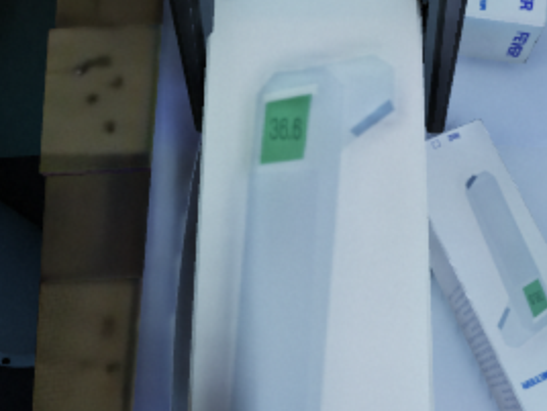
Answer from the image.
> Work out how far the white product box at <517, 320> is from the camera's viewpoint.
31.6cm
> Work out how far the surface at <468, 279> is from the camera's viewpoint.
32.4cm
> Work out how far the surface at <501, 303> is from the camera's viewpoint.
31.9cm
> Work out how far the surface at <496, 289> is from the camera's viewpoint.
32.1cm
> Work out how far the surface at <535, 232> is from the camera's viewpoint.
32.7cm
